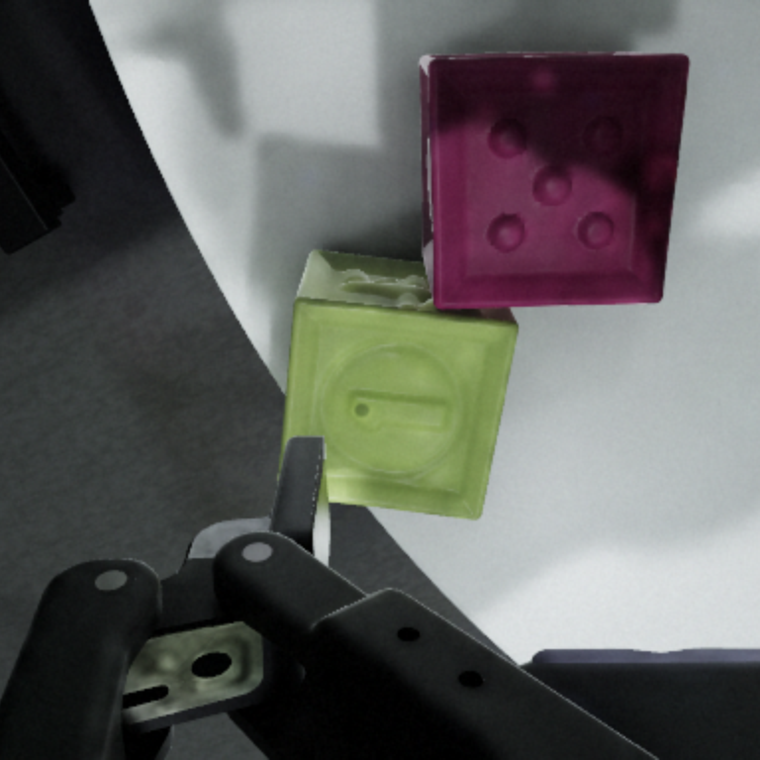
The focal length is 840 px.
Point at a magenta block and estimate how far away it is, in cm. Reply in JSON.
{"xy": [499, 141], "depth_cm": 17.9}
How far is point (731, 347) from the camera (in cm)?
25.1
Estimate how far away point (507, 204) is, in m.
0.186
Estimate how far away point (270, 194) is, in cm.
23.6
